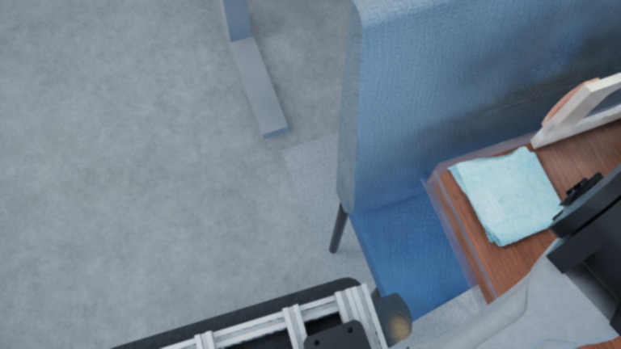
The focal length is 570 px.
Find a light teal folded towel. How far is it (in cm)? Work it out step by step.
Location: (499, 197)
Edges: (489, 157), (531, 235)
Size in the image = √((531 - 489)² + (235 - 157)²) = 89 px
Physical size ≈ 10.9 cm
Depth = focal length × physical size / size in the image = 570 × 10.9 / 89 = 69.8 cm
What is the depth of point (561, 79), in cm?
79.3
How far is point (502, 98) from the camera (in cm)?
78.0
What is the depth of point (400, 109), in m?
0.715
